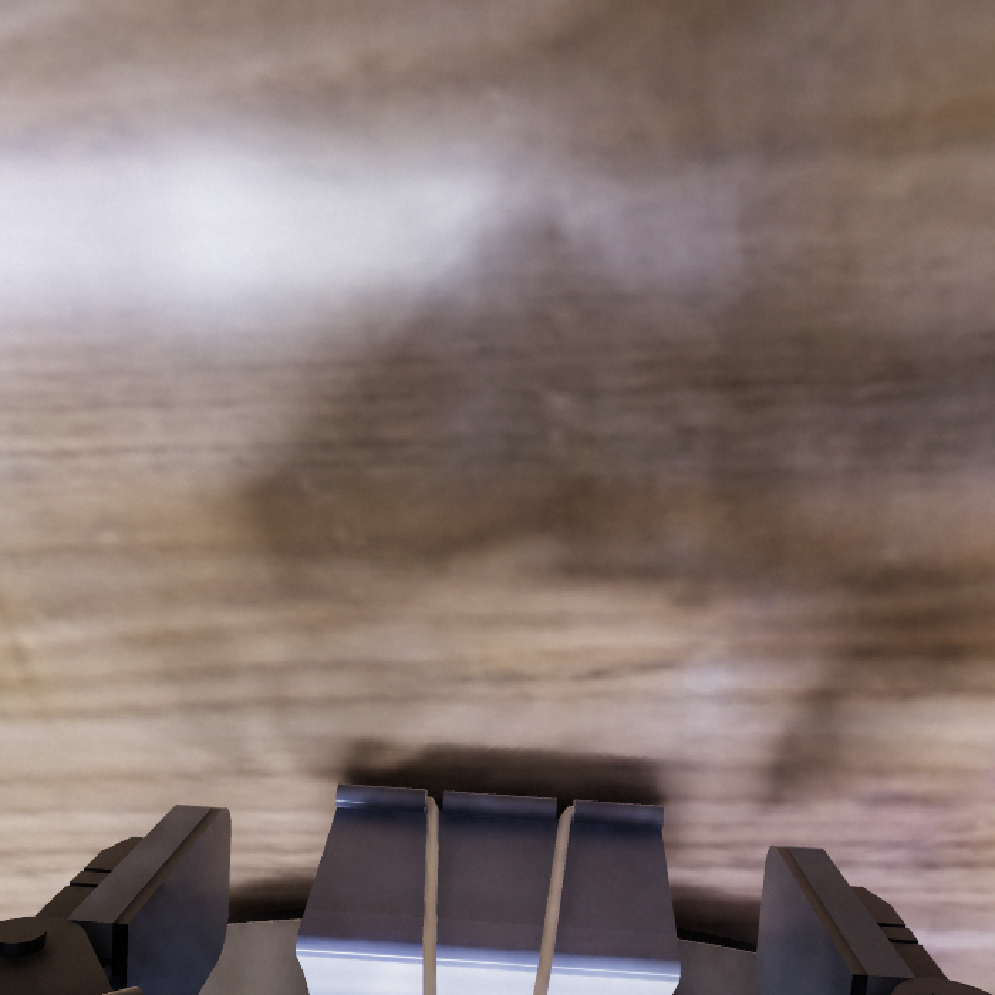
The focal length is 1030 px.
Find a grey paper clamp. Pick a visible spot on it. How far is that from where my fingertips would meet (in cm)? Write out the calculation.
Where the fingertips would meet: at (495, 883), depth ≈ 14.8 cm
Grey paper clamp: at (380, 941), depth ≈ 13.6 cm
Ahead = object depth - fingertip depth = 13.6 - 14.8 = -1.2 cm
Right of the fingertips ≈ -1.5 cm
Down from the fingertips ≈ 0.4 cm
Distance = sqrt(ahead^2 + right^2 + down^2) = sqrt((-1.2)^2 + (-1.5)^2 + 0.4^2) = 2.0 cm
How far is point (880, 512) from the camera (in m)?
0.13
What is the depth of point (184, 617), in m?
0.15
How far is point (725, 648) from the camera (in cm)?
14.6
